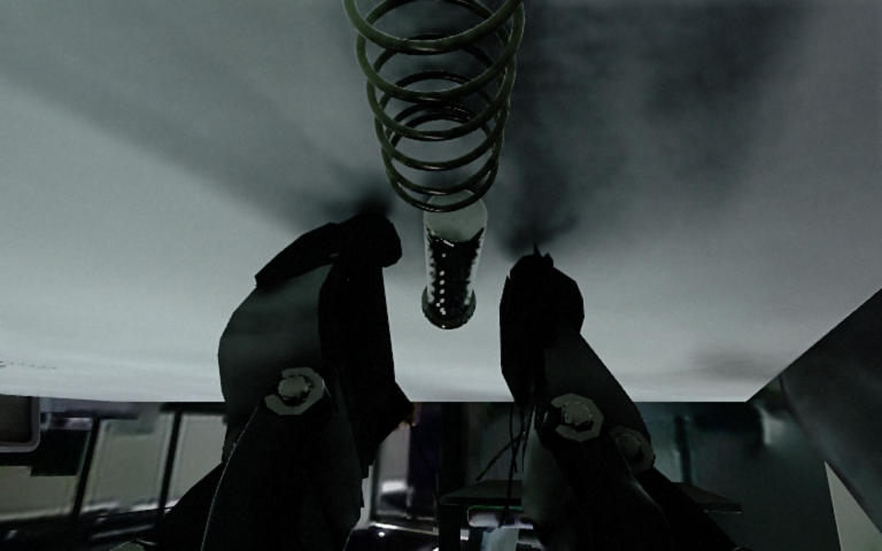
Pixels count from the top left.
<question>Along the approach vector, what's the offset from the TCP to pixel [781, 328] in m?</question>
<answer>About 0.044m.</answer>
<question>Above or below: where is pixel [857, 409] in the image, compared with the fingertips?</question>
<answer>Below.</answer>
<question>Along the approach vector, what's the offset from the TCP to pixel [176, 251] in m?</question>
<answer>About 0.007m.</answer>
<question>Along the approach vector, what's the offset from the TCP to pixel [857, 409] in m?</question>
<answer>About 0.061m.</answer>
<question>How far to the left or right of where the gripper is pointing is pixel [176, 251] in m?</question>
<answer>0.074m to the left.</answer>
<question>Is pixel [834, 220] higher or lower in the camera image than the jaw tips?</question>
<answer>Higher.</answer>
